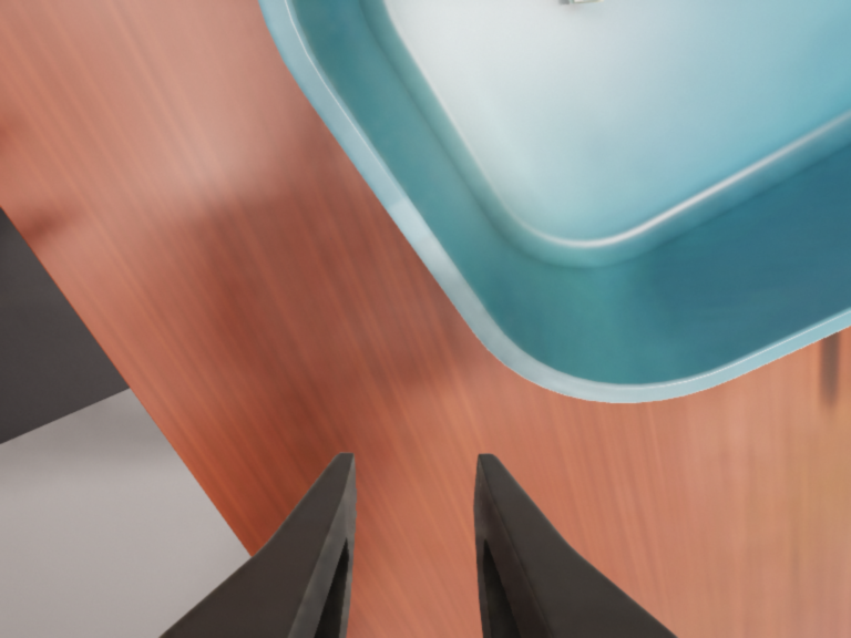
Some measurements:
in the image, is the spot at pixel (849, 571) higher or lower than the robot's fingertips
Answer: lower
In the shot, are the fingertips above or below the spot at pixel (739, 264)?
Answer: below
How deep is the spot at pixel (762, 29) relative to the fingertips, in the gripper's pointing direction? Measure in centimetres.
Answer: 10.6
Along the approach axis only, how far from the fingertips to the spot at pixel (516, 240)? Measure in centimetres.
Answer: 10.2
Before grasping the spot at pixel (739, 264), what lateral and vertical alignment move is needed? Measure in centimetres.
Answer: right by 9.4 and up by 1.0
